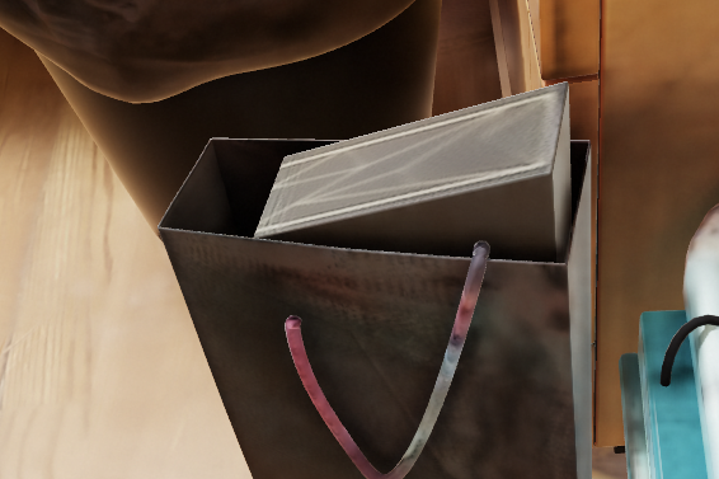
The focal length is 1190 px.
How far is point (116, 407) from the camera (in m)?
0.675
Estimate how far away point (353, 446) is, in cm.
48.9
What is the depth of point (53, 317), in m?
0.732
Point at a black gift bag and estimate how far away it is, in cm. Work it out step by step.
Location: (455, 452)
Opposite edges: (208, 364), (591, 364)
Size in pixels = 591 − 208 = 383 px
Real size ≈ 15.4 cm
Distance from the camera = focal length × real size / size in pixels = 1190 × 15.4 / 383 = 47.8 cm
